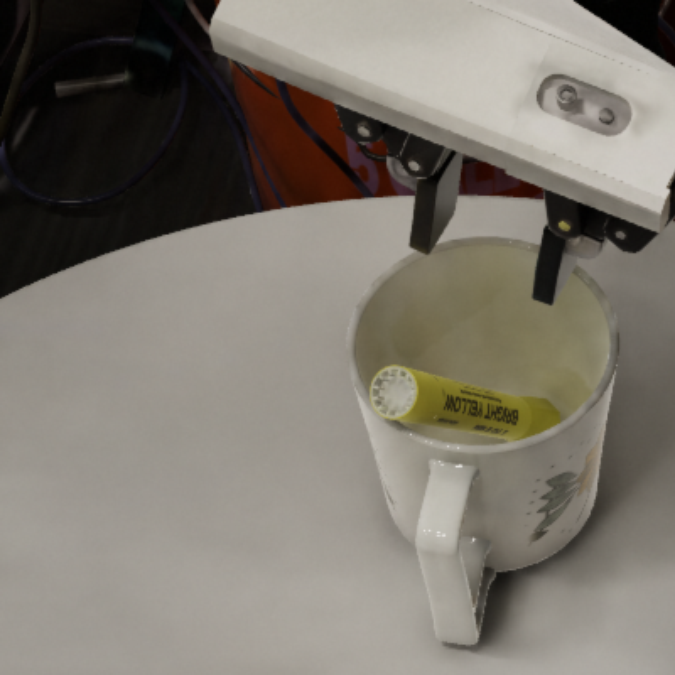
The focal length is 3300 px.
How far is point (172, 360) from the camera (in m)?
1.253
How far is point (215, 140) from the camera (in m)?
2.302
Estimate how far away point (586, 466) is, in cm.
115.6
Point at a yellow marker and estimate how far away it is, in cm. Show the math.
Location: (442, 405)
Edge pixels: (445, 428), (455, 379)
Span in the image = sqrt((455 - 445)**2 + (428 - 379)**2) = 50 px
True span ~ 1.7 cm
Distance = focal length * true span / span in the image = 3300 * 1.7 / 50 = 112.2 cm
